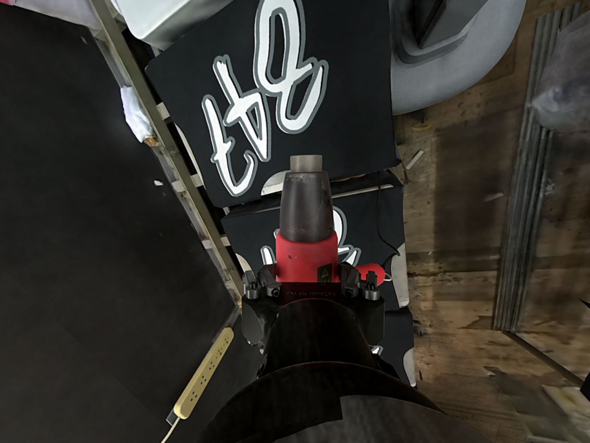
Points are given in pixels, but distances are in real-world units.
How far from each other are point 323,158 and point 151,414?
2.743ft

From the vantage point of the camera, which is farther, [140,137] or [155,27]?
[140,137]

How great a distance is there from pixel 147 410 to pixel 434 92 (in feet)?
4.802

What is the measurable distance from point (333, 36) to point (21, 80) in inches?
26.13

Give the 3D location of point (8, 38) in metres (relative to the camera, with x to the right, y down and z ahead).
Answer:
(-0.601, -0.382, 0.362)

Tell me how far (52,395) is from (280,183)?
0.648 meters

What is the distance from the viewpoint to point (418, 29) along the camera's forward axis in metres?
0.574

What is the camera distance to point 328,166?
444mm

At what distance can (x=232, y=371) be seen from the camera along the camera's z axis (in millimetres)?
752

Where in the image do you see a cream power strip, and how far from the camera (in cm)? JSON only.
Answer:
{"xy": [215, 350], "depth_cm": 61.1}

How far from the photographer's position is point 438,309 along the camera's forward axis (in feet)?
4.641

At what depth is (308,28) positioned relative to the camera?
34.9 cm

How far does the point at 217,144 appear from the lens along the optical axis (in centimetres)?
49.6

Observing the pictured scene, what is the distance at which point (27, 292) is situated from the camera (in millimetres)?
335

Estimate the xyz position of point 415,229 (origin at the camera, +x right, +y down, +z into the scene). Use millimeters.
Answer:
(844, 53, 1207)

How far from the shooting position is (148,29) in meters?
0.422

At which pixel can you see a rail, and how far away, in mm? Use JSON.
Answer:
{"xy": [133, 75], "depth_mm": 477}

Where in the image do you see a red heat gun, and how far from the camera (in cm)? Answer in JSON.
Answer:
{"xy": [307, 186], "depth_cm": 15.9}

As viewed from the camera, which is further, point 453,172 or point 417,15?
point 453,172

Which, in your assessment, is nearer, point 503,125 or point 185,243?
point 185,243
